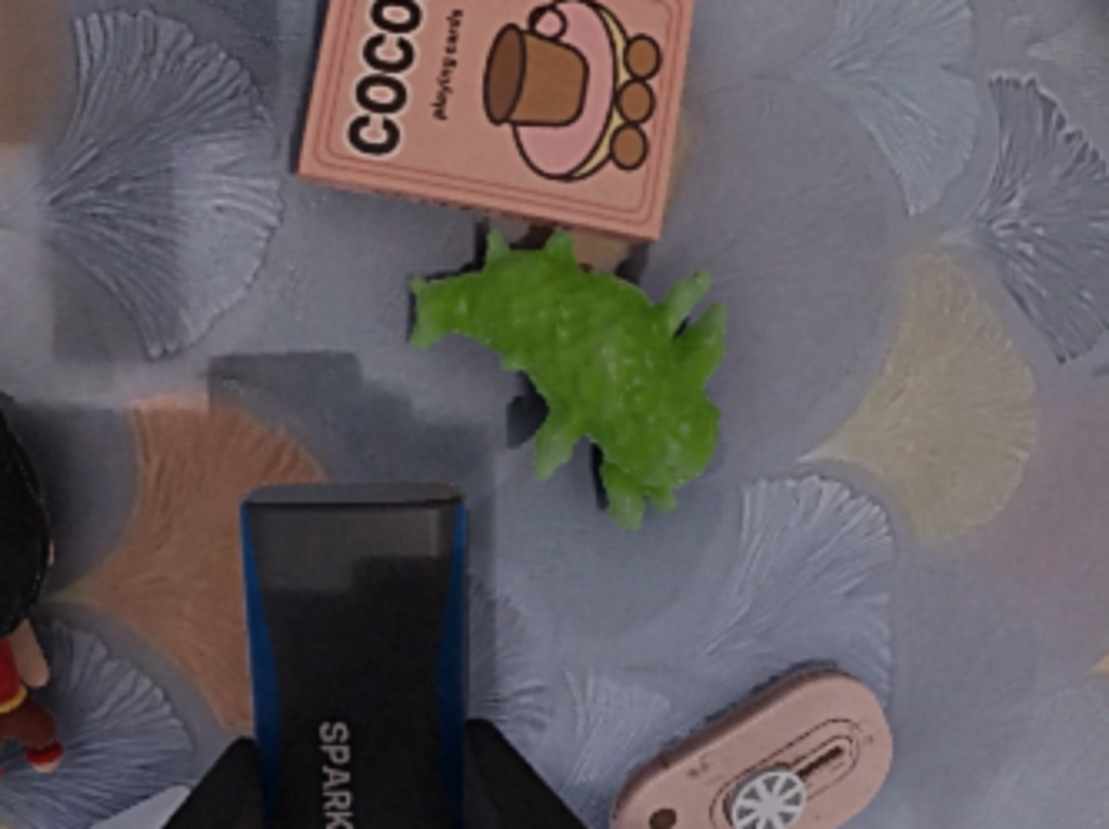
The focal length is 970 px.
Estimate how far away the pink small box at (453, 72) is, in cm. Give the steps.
Real span: about 5.4 cm
Edge pixels: (320, 48), (678, 114)
Apparent span = sqrt((678 - 320)^2 + (114 - 48)^2) = 364 px
Depth = focal length * real span / apparent span = 970 * 5.4 / 364 = 14.4 cm
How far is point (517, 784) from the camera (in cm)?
8.3
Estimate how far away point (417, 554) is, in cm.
9.6
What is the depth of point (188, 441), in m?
0.153
